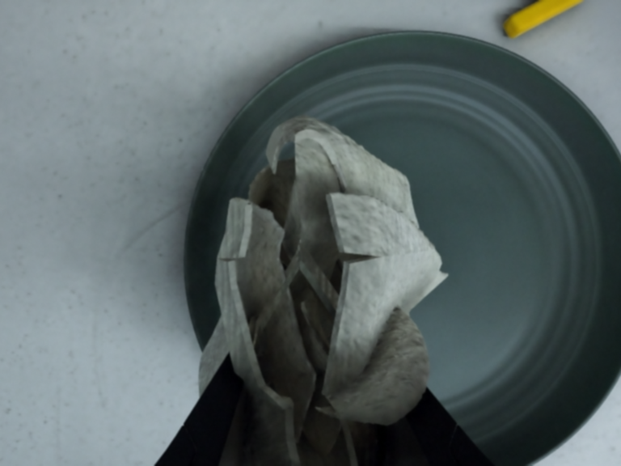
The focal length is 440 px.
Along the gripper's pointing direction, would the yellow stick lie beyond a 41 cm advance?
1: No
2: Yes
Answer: 1
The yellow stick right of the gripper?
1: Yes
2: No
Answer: 1
